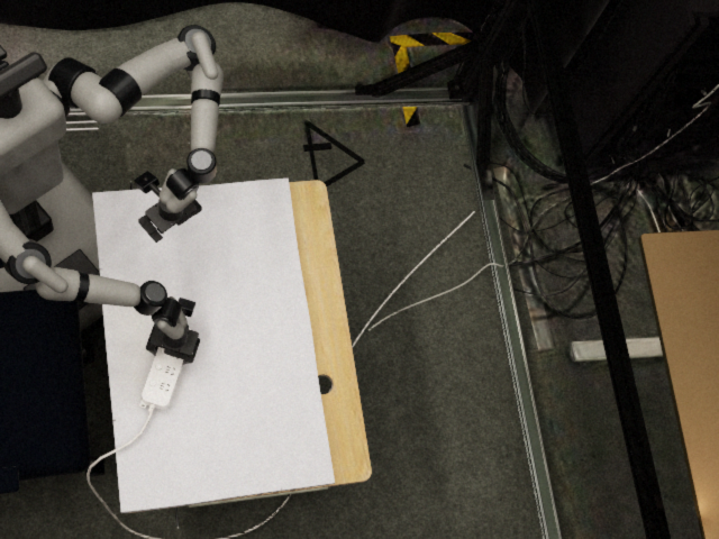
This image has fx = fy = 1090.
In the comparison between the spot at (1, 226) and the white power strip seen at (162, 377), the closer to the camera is the spot at (1, 226).
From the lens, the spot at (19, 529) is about 309 cm away.
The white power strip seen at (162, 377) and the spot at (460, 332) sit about 122 cm from each other.
